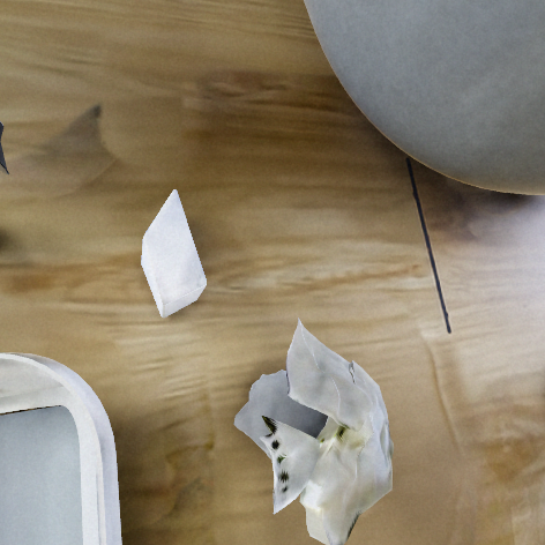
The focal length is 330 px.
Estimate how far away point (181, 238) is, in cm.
23.9
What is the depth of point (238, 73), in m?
0.360
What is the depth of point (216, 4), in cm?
37.9
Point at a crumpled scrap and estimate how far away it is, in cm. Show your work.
Position in the image: (321, 426)
Endpoints: (273, 495), (368, 374)
Size in the image = √((368 - 273)² + (495 - 374)²) = 154 px
Physical size ≈ 8.9 cm
Distance from the camera = focal length · physical size / size in the image = 330 · 8.9 / 154 = 19.1 cm
